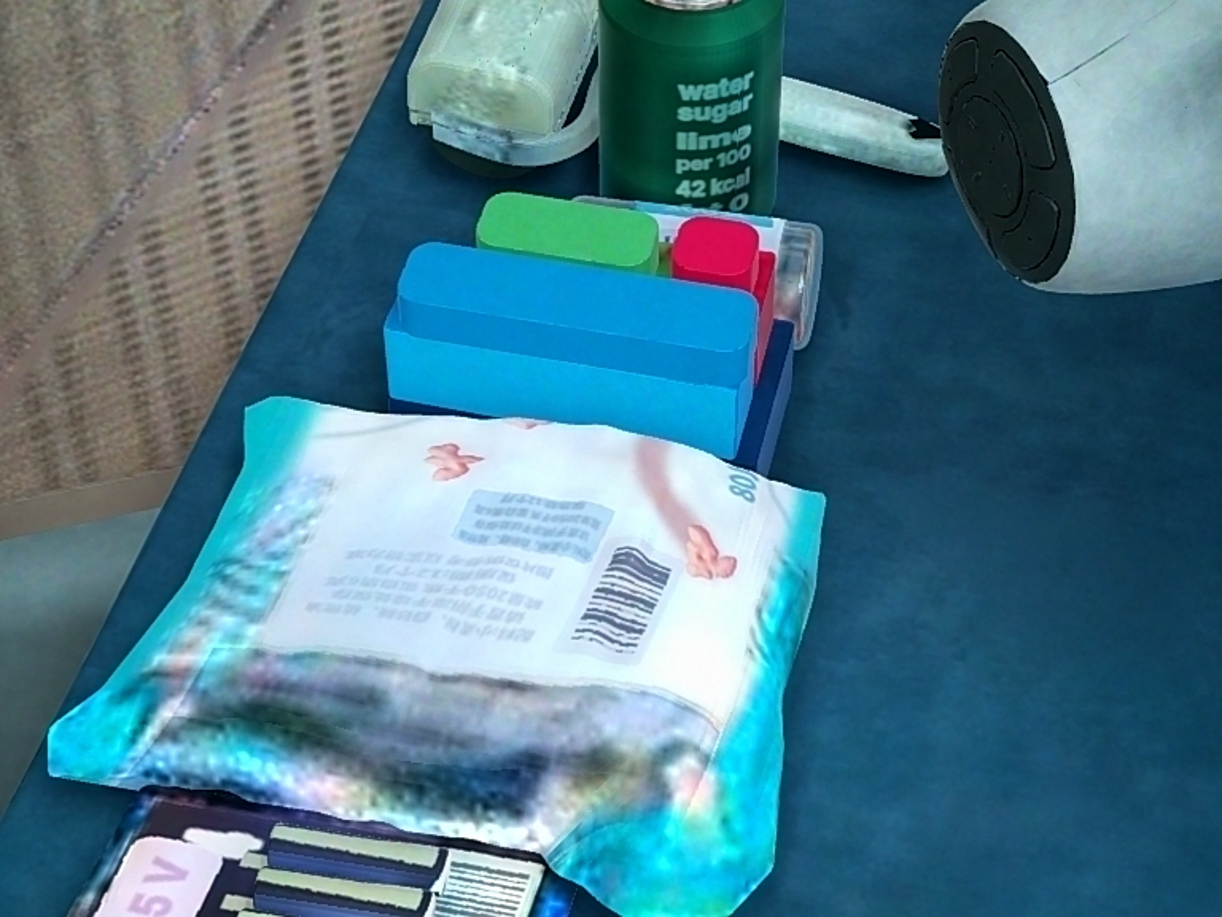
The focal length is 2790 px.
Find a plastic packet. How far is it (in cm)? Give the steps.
Position in the image: (452, 634)
Edges: (192, 567), (781, 711)
Apparent size = √((781 − 192)² + (711 − 567)²) = 606 px
True size ≈ 18.5 cm
Distance from the camera = focal length × true size ÷ apparent size = 2790 × 18.5 ÷ 606 = 85.2 cm
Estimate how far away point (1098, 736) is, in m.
0.852
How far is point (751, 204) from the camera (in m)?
0.988
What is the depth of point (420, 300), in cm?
87.3
